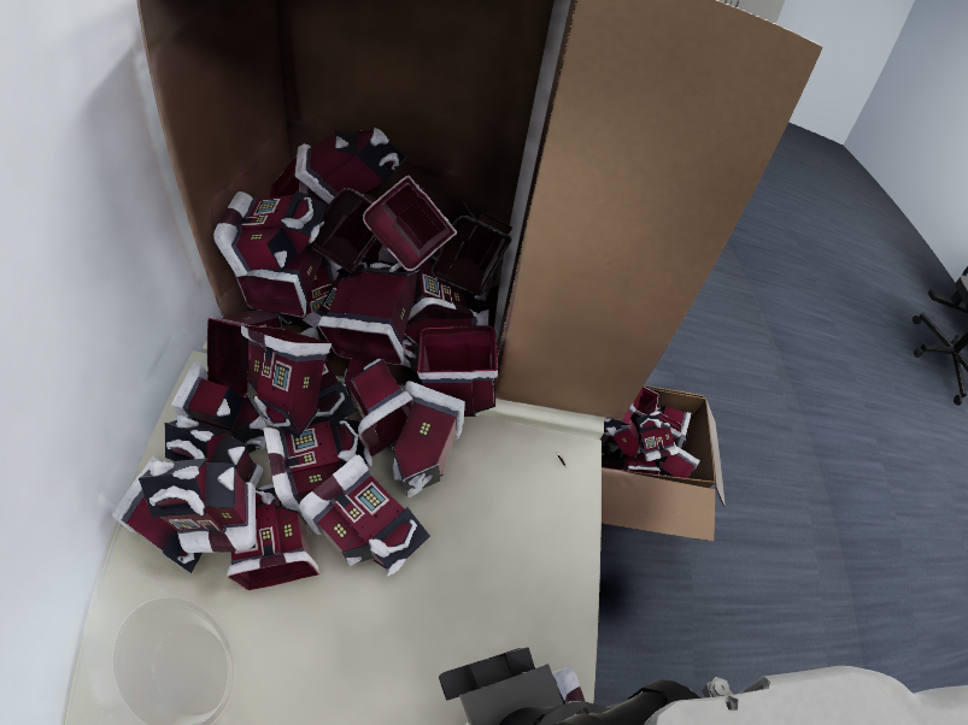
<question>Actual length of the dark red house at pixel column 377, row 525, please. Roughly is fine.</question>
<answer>about 12 cm</answer>
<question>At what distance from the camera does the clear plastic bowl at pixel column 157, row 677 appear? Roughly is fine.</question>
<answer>about 41 cm</answer>
